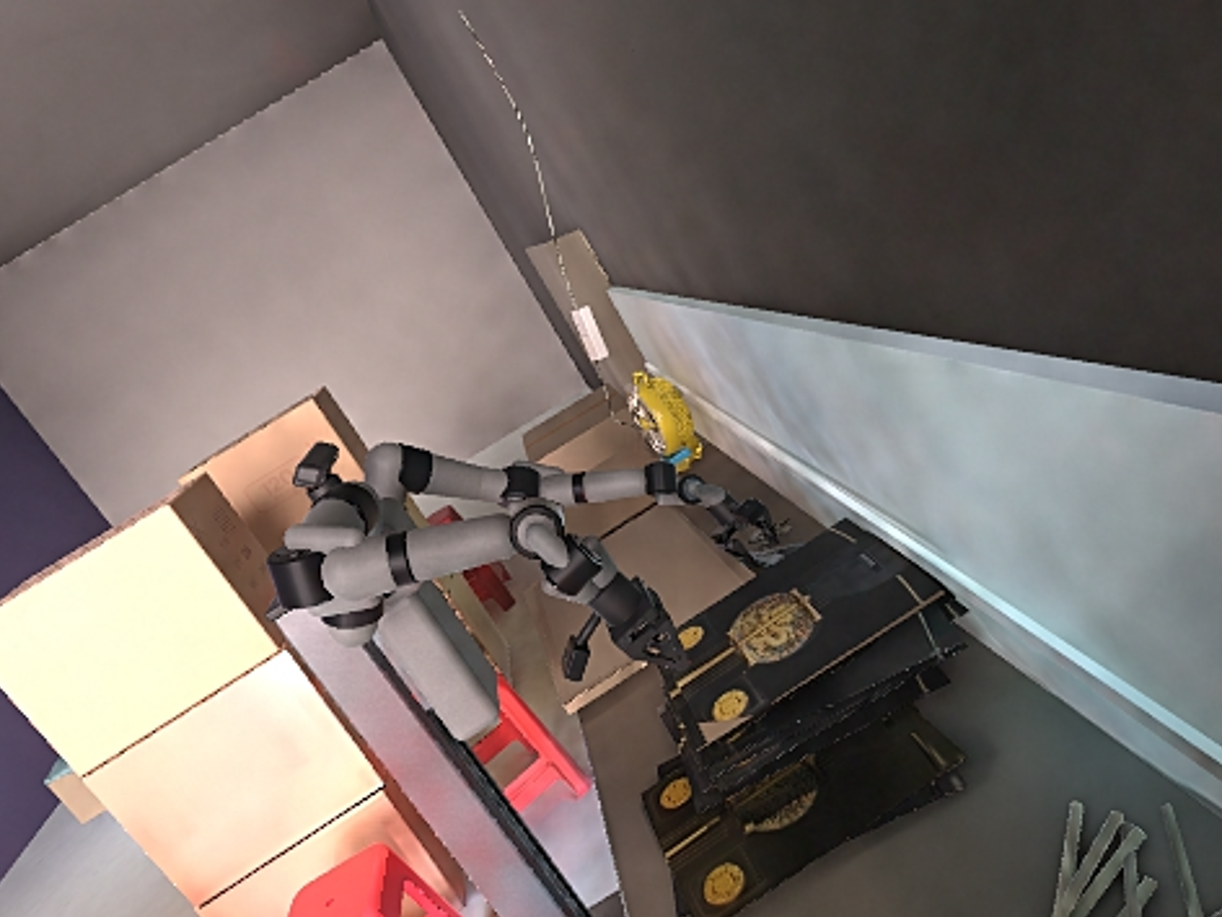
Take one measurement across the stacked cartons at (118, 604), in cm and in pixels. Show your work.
True size ≈ 49.3 cm
Endpoints: (81, 546), (186, 711)
Size in pixels = √((186 - 81)² + (711 - 546)²) = 196 px
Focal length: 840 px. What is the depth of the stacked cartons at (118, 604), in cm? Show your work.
Distance from the camera = focal length × true size / size in pixels = 840 × 49.3 / 196 = 211.3 cm
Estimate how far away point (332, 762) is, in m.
2.242
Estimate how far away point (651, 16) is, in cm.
107.2
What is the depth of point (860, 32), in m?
0.670
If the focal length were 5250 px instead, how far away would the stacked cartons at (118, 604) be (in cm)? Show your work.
Distance from the camera = focal length × true size / size in pixels = 5250 × 49.3 / 196 = 1320.5 cm
